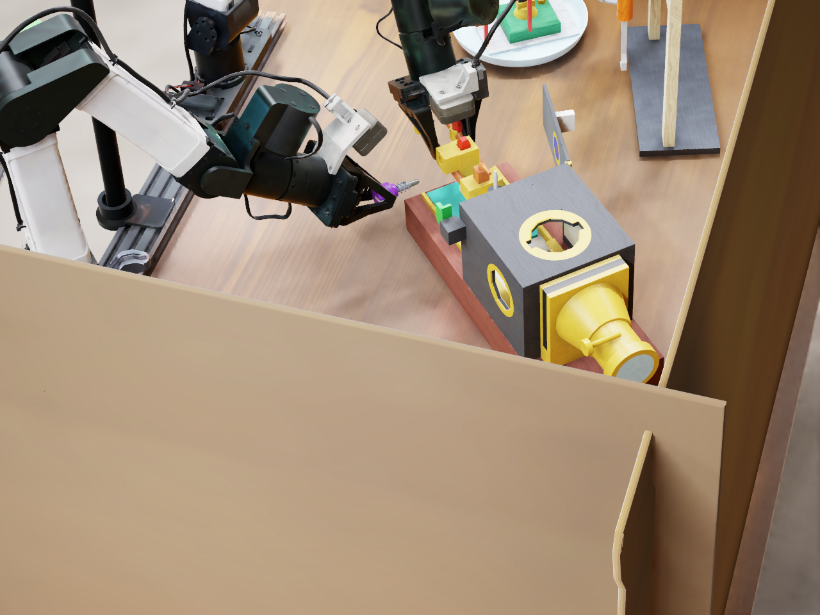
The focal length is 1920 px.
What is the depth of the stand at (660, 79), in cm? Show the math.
Actual size ≈ 10.2 cm
Edges: (630, 83), (708, 73)
Size in the image = √((708 - 630)² + (83 - 73)²) = 79 px
Distance from the camera = focal length × actual size / size in the image = 1920 × 10.2 / 79 = 247.9 cm
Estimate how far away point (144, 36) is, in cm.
387.3
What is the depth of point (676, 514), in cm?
113.0
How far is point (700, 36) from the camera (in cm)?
253.8
